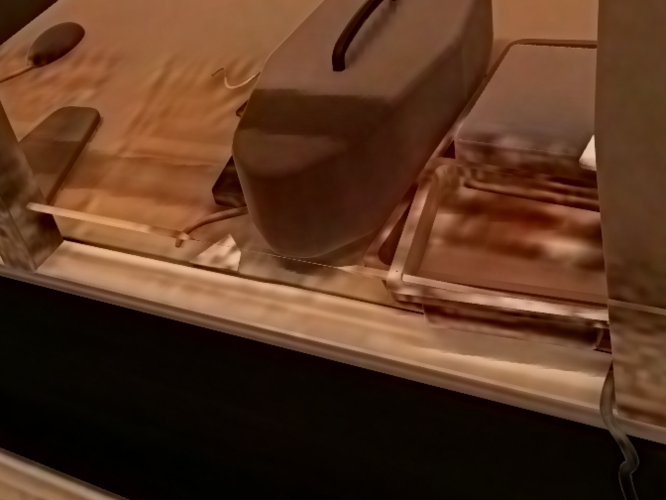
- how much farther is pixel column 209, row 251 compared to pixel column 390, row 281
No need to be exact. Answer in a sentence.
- The front-to-back separation from pixel column 390, row 281 back to pixel column 209, row 251 is 16 centimetres.
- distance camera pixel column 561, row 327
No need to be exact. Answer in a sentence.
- The range from the camera to pixel column 561, row 327 is 64 centimetres.
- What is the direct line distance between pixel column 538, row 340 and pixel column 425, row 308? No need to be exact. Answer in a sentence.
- The 3D distance between pixel column 538, row 340 and pixel column 425, row 308 comes to 8 centimetres.
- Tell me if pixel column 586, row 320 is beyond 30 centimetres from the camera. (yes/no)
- Yes
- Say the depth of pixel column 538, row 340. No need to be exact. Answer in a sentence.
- The z-distance from the camera to pixel column 538, row 340 is 66 centimetres.
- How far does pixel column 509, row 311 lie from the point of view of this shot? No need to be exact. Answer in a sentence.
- Pixel column 509, row 311 lies at roughly 62 centimetres from the camera.
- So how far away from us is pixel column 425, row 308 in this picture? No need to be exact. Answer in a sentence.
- In camera coordinates, pixel column 425, row 308 has a depth of 67 centimetres.
